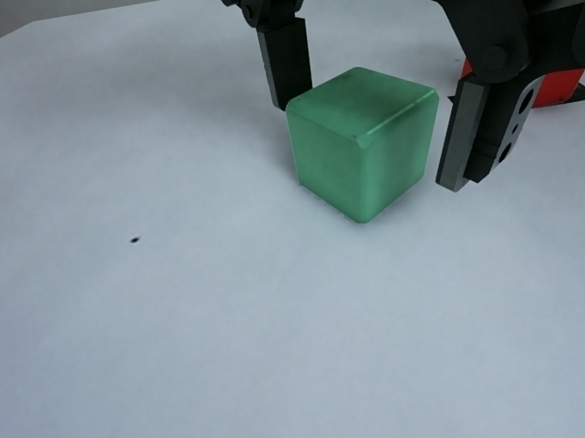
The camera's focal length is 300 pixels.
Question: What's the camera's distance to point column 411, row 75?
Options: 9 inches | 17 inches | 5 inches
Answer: 9 inches

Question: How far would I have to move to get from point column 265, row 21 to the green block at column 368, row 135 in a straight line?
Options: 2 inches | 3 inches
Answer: 3 inches

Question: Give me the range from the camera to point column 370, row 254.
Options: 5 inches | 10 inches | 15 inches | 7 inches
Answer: 5 inches

